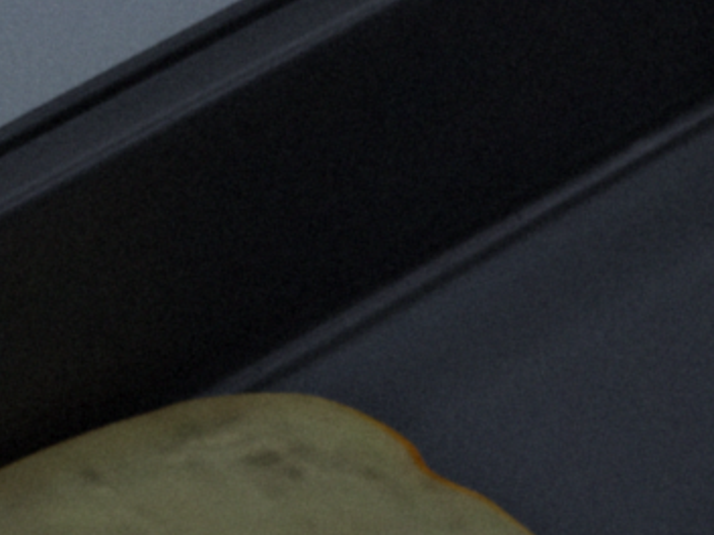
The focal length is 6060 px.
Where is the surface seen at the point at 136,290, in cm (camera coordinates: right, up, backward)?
(-3.7, -0.4, -100.9)

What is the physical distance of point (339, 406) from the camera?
3.337 ft

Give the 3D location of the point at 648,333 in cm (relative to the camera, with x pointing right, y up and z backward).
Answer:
(5.1, -1.1, -105.7)

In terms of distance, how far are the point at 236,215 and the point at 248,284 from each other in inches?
0.60

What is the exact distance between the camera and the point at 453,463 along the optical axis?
1.027m

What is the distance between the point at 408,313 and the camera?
105.5 cm

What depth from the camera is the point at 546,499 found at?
1.022 metres

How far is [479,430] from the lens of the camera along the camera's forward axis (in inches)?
40.70

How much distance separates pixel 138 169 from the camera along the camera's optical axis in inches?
39.27

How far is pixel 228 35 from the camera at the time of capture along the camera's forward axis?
101.8cm

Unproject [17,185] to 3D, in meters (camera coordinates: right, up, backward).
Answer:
(-0.055, 0.013, -0.983)

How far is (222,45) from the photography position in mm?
1016

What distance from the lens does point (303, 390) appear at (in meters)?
1.038

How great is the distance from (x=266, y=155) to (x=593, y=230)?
8.1 centimetres

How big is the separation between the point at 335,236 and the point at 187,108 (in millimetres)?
50
